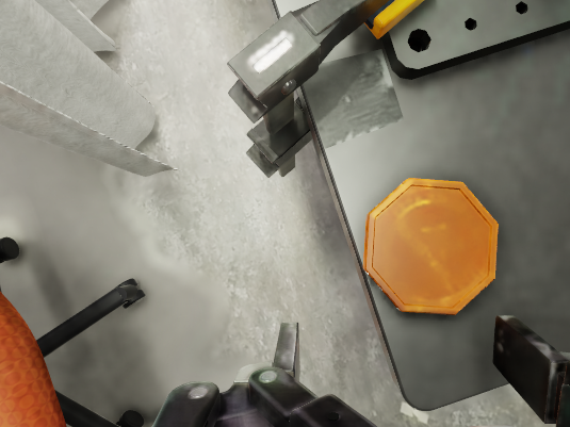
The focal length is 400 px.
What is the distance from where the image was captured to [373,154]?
0.199 metres

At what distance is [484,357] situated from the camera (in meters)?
0.189

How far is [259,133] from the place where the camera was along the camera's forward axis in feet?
0.786

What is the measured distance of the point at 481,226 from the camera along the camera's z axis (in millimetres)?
187

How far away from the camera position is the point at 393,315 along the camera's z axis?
0.193 m

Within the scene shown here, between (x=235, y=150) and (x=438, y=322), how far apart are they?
2.883 ft

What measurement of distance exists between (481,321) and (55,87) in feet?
2.371

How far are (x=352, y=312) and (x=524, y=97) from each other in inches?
33.21

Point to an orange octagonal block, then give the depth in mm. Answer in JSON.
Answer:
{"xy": [435, 269], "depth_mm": 186}

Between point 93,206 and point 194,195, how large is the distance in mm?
247

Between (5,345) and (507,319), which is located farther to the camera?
(5,345)

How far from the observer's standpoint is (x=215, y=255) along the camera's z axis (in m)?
1.010

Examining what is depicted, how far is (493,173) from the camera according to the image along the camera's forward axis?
0.195 meters

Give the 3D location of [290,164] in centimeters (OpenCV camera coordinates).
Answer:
(0.6, -4.4, 37.1)

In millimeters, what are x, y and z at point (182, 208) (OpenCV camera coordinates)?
(-247, -10, 1022)

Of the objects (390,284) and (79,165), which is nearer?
(390,284)

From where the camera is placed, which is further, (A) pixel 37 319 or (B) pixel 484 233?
(A) pixel 37 319

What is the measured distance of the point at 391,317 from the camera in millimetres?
193
